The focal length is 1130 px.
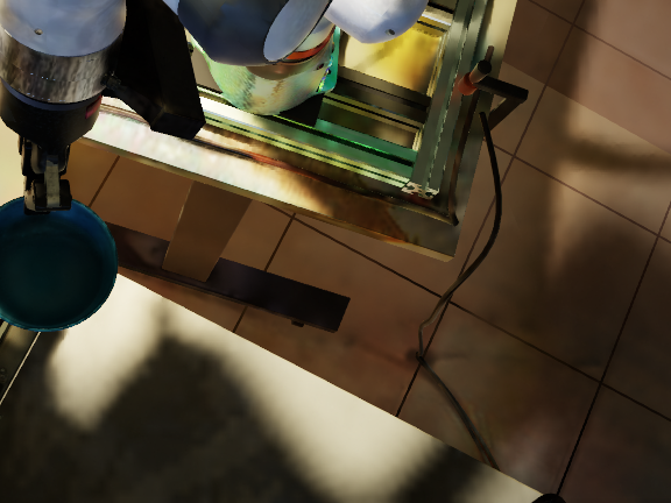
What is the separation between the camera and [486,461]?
7.211 ft

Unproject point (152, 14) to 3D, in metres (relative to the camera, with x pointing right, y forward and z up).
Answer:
(-0.137, 0.840, 0.177)

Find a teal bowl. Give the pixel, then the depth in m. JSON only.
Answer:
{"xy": [29, 257], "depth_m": 0.943}

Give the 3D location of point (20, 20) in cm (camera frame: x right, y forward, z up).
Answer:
(-20.3, 72.0, 14.9)

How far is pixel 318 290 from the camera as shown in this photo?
2.094 metres

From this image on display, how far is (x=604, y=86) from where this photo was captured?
8.151ft

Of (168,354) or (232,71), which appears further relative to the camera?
(232,71)

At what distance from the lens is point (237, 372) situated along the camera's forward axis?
1193mm

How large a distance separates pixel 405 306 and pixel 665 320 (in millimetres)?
566

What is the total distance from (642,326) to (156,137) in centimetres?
132.2

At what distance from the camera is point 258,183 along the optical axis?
1417 millimetres

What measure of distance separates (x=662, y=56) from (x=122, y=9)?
79.04 inches

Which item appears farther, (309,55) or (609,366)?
(609,366)

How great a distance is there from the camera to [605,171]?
2430 mm

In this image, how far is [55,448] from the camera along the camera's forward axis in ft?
3.708

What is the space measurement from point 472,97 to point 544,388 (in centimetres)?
93.9

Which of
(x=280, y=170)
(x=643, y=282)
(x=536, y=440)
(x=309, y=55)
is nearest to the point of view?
(x=309, y=55)

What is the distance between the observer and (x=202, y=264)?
6.329ft
